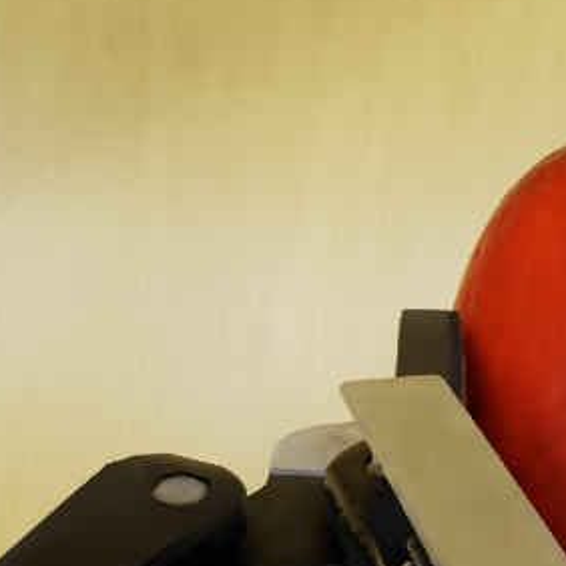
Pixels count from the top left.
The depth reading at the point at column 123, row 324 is 0.30 meters.
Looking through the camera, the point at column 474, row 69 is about 0.28 meters away.
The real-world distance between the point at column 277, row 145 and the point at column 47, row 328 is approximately 0.06 meters.
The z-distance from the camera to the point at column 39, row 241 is 0.29 meters.
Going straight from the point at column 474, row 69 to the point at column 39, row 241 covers 0.10 meters.
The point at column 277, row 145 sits 0.28 meters from the camera.
